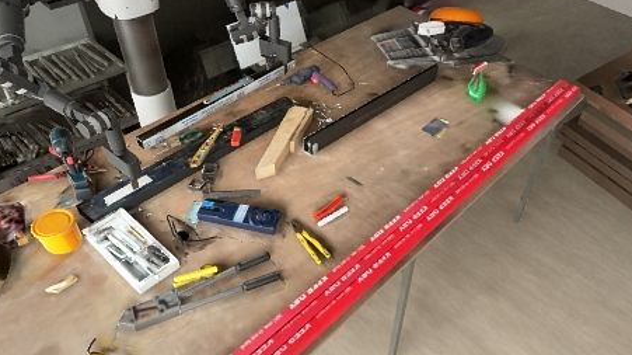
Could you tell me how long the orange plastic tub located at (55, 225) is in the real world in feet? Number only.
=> 0.5
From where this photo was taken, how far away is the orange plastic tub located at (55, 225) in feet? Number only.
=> 5.5
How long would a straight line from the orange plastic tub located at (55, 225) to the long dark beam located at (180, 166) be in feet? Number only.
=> 1.5
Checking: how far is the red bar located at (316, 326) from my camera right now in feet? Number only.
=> 5.1
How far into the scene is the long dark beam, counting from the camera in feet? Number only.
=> 6.5
